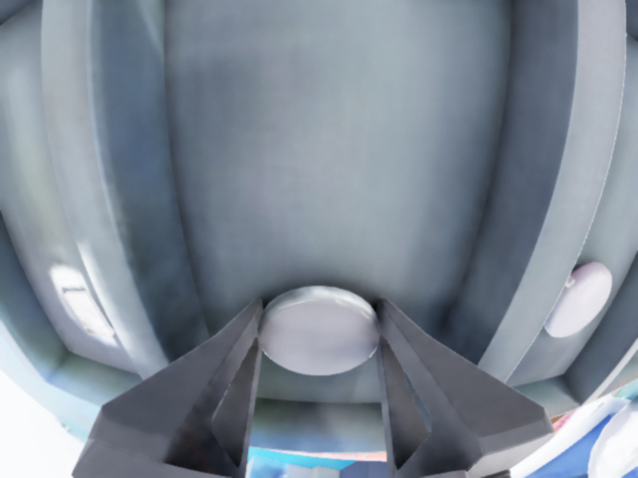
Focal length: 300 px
What's the z-distance of pixel x=340, y=66 from the camera, in cm? Return JSON.

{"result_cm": 7.2}

How far back from the lens is pixel x=220, y=14, in cm? Return JSON.

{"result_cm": 6.3}

Depth of pixel x=271, y=200 from the viewer, in cm? Return JSON.

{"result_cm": 9.1}

Please report the distance between the lens and pixel x=514, y=4. Report lengths in cm. Return JSON.

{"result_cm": 5.6}

i need the depth for pixel x=491, y=64
Report lengths in cm. Return JSON.

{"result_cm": 6.8}

